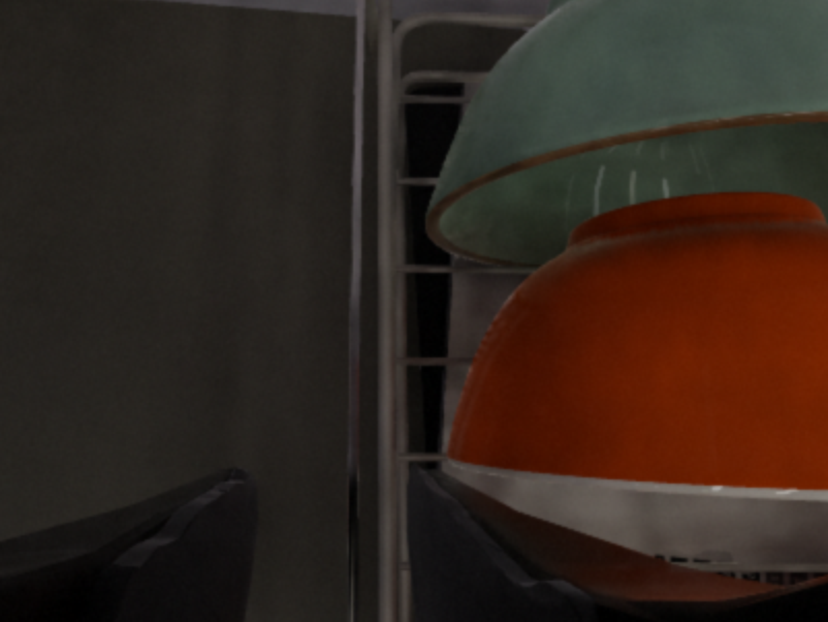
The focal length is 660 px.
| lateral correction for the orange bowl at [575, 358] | right |
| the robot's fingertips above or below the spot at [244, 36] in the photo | below |
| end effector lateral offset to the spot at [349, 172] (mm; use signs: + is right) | 4 |
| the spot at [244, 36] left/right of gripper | left |
